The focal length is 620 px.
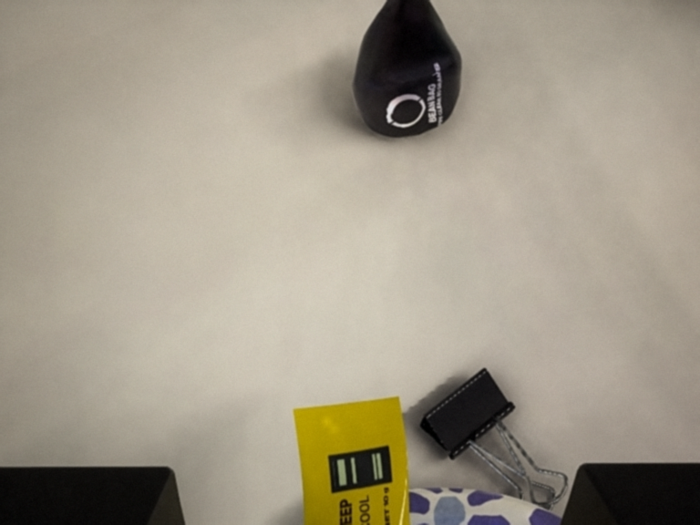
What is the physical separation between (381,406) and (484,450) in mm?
79

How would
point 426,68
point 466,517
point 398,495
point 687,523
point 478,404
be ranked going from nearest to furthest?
point 687,523
point 398,495
point 466,517
point 478,404
point 426,68

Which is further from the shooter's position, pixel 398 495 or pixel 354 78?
pixel 354 78

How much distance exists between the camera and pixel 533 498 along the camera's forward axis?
0.217 metres

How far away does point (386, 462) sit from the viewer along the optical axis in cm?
16.6

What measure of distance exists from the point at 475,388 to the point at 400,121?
0.471 ft

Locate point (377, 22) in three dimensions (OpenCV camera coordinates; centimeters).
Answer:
(1.4, -11.8, 30.6)

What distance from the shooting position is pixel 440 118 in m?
0.323

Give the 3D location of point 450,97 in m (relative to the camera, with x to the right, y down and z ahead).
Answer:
(0.051, -0.083, 0.315)

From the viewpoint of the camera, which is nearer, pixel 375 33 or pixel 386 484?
pixel 386 484

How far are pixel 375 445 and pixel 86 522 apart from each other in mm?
127

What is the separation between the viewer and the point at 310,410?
172 millimetres

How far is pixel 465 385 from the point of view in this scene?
24.5cm

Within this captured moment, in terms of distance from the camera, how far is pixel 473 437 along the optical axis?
24.0 cm

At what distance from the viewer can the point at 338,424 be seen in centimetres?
17.1

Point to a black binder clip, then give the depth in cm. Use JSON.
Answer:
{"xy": [483, 400], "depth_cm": 24.5}

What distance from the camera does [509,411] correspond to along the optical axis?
24.4 centimetres

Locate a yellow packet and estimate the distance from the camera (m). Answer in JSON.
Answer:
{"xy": [370, 458], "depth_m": 0.166}

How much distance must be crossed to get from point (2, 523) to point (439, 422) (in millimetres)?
205
